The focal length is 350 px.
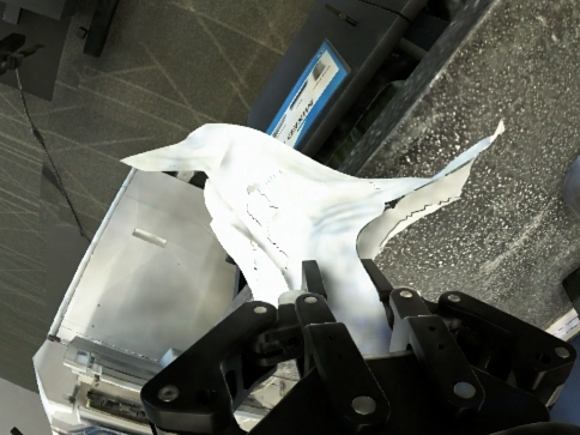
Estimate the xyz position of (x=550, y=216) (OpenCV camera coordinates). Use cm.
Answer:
(27.7, -0.4, 29.8)

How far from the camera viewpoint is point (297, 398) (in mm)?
78

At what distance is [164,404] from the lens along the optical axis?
7.0cm

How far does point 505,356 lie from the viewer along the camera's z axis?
10.6 cm

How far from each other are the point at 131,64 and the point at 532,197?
1.118 meters

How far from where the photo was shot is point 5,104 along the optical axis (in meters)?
0.980

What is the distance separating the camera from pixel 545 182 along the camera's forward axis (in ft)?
0.889

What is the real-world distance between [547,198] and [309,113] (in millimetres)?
323

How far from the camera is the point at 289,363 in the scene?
46.0 cm

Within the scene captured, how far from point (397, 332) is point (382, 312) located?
0.018 m

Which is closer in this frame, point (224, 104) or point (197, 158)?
point (197, 158)

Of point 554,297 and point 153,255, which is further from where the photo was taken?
point 153,255

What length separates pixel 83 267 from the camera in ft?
2.495

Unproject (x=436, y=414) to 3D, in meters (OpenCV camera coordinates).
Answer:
(0.036, 0.047, 0.070)

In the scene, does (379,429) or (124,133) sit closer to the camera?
(379,429)

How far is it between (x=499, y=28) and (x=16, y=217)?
1879mm

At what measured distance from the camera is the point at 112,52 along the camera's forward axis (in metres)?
0.932
